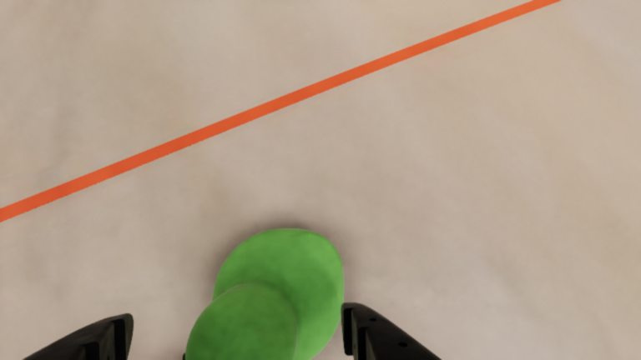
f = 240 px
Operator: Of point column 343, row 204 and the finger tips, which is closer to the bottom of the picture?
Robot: The finger tips
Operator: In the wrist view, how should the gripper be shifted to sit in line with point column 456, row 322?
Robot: Right by 6.0 centimetres and down by 1.6 centimetres
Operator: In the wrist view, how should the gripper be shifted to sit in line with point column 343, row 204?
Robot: Right by 1.7 centimetres and up by 2.8 centimetres
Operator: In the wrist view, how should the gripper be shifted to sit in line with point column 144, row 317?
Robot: Left by 5.7 centimetres and down by 1.3 centimetres
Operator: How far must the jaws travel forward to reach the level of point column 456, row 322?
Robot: Approx. 2.4 centimetres
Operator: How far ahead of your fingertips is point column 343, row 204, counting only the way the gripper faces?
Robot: Approx. 3.1 centimetres
